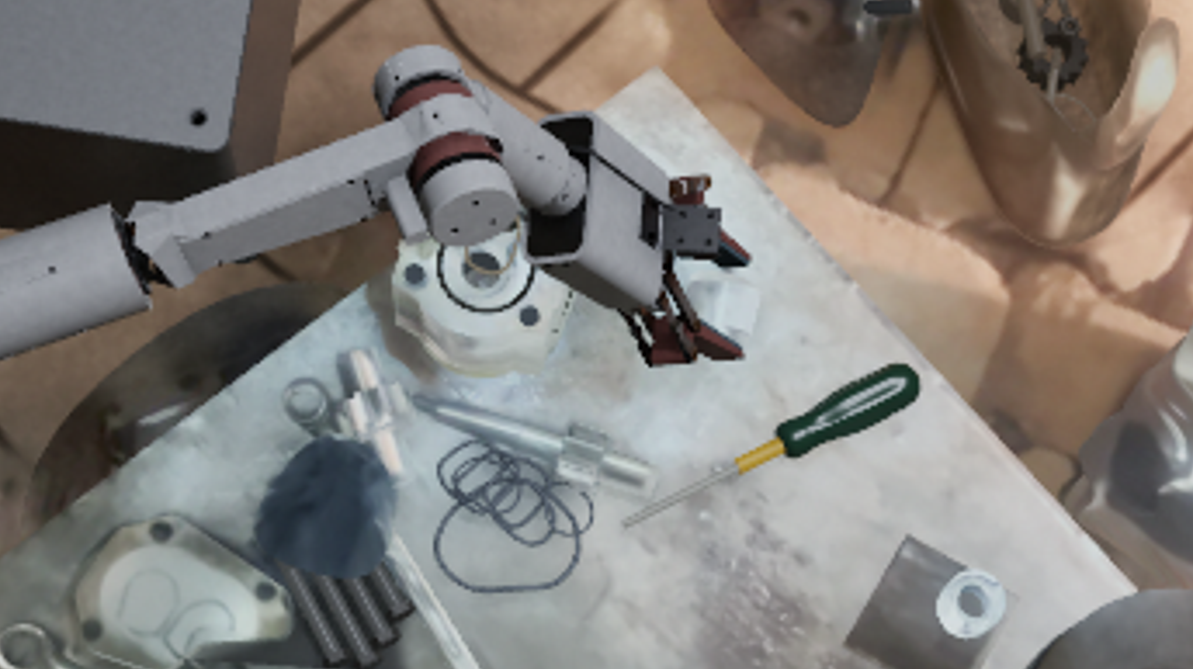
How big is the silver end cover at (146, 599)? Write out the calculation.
Physical size ~ 10.3 cm
Edge pixels: (80, 620), (252, 568)
Apparent size = sqrt((252 - 80)**2 + (620 - 568)**2) = 180 px
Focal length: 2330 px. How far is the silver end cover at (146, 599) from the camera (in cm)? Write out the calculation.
Depth = focal length * physical size / apparent size = 2330 * 10.3 / 180 = 133.3 cm
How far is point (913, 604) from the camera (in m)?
1.459
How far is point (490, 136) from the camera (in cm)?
113.1
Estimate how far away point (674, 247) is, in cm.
131.3
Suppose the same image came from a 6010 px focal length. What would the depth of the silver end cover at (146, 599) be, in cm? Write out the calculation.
Depth = focal length * physical size / apparent size = 6010 * 10.3 / 180 = 343.9 cm
